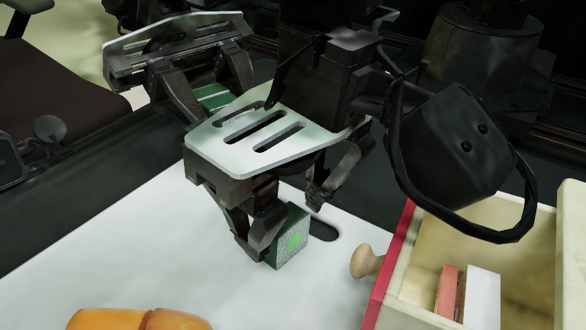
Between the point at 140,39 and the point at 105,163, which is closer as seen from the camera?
the point at 140,39

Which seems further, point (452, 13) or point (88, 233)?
point (452, 13)

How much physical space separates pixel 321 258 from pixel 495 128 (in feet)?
0.567

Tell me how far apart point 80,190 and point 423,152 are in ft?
1.066

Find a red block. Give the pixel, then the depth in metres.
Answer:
[441,305], 0.250 metres

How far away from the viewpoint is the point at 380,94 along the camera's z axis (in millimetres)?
193

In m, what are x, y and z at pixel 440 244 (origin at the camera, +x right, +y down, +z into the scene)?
(0.107, 0.058, 0.287)

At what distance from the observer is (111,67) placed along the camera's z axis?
337 millimetres

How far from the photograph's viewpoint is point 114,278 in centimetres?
28.8

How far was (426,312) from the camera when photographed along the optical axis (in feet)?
0.588

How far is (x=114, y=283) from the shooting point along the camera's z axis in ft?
0.936

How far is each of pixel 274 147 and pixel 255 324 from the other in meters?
0.137

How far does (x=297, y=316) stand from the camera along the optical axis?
10.74 inches

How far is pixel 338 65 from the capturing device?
18.5 cm

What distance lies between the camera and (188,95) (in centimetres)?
35.1

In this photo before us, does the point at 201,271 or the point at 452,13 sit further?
the point at 452,13

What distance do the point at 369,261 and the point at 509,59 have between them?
0.345 meters

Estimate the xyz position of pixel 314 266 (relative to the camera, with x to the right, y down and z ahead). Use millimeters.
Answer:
(17, 79, 307)
